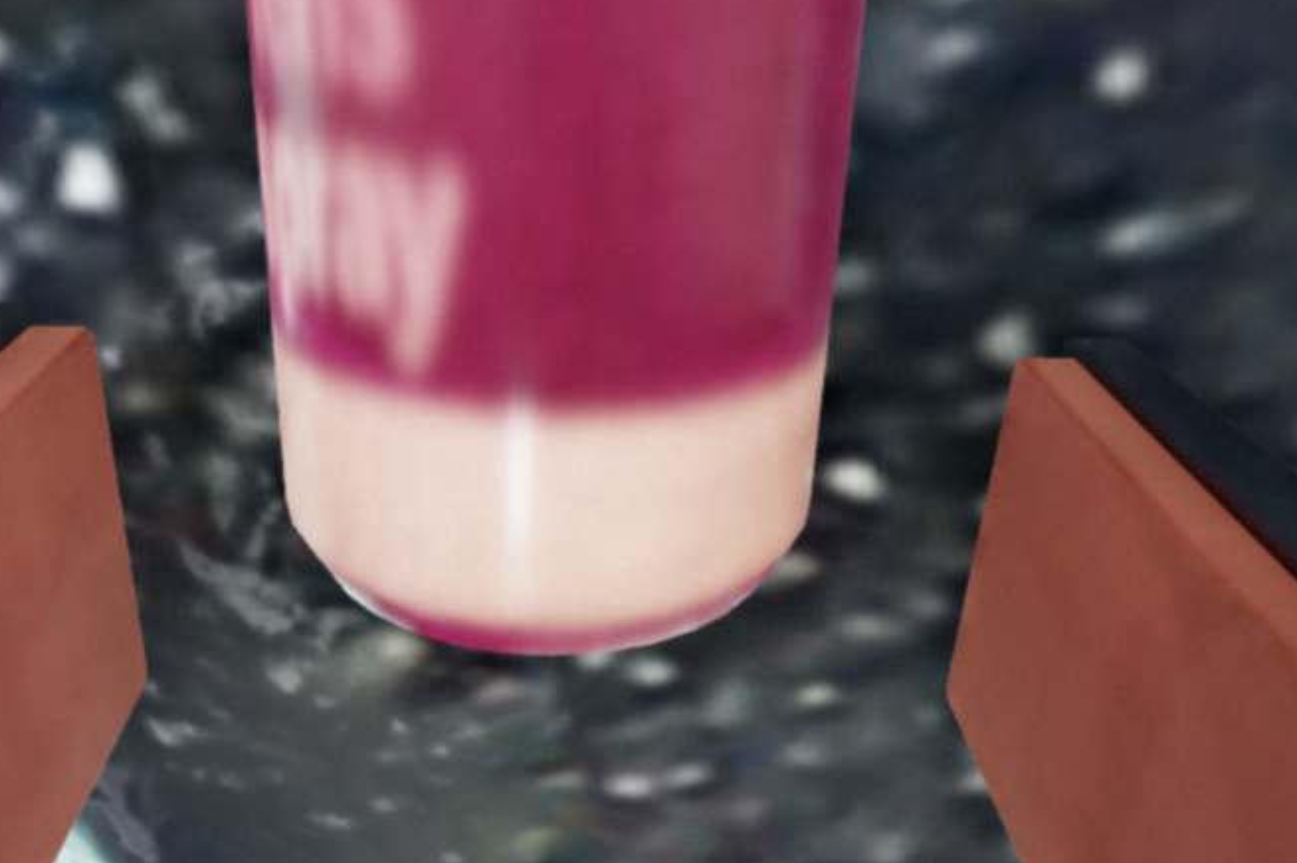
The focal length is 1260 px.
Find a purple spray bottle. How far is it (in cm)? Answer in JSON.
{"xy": [541, 250], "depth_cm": 5.3}
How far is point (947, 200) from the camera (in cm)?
8.3
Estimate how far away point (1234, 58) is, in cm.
8.0
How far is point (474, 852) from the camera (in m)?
0.110
